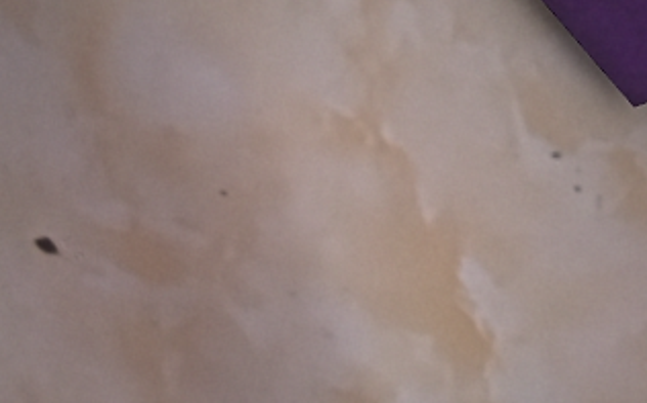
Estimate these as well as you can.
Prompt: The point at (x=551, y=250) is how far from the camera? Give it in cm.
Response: The camera is 19.3 cm from the point at (x=551, y=250).

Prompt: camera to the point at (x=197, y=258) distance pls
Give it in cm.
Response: The point at (x=197, y=258) sits about 22.4 cm away.

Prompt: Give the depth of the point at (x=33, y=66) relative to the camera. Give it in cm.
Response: I'd estimate 21.5 cm.

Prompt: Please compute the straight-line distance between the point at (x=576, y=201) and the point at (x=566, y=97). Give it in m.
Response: roughly 0.018 m

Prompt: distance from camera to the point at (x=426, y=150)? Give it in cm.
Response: The depth is 19.2 cm.

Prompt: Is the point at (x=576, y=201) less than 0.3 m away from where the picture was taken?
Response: Yes.

